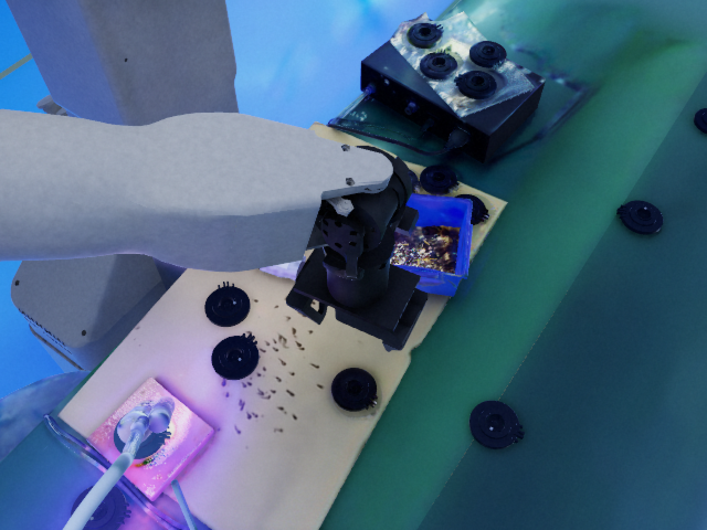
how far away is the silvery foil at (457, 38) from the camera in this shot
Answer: The silvery foil at (457, 38) appears at a camera distance of 1013 mm.
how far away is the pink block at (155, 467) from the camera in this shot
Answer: The pink block at (155, 467) appears at a camera distance of 694 mm.
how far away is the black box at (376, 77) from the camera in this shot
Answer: The black box at (376, 77) appears at a camera distance of 984 mm.
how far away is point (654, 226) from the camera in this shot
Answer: Point (654, 226) appears at a camera distance of 885 mm.
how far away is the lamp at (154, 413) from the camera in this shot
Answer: The lamp at (154, 413) appears at a camera distance of 591 mm.
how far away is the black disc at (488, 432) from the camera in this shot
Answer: The black disc at (488, 432) appears at a camera distance of 725 mm.
